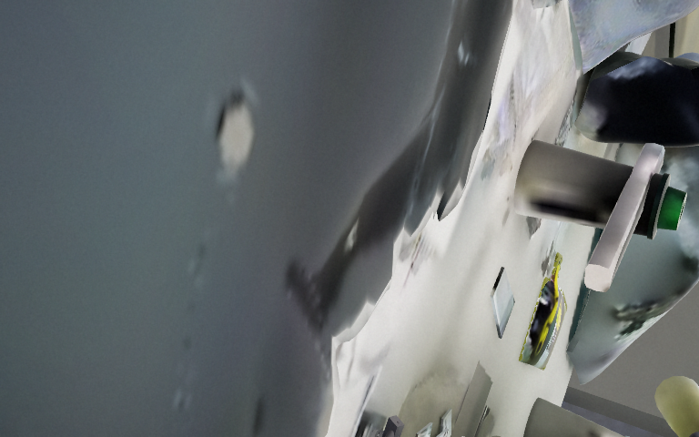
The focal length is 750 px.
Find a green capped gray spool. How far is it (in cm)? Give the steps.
Location: (566, 175)
Opposite edges: (561, 221), (580, 152)
Span in the image = sqrt((580 - 561)^2 + (221 - 152)^2) = 72 px
Physical span ≈ 5.7 cm
Distance from the camera = focal length * physical span / span in the image = 750 * 5.7 / 72 = 59.4 cm
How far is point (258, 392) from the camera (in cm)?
27.7
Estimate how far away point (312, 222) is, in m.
0.273
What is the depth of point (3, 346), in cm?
16.7
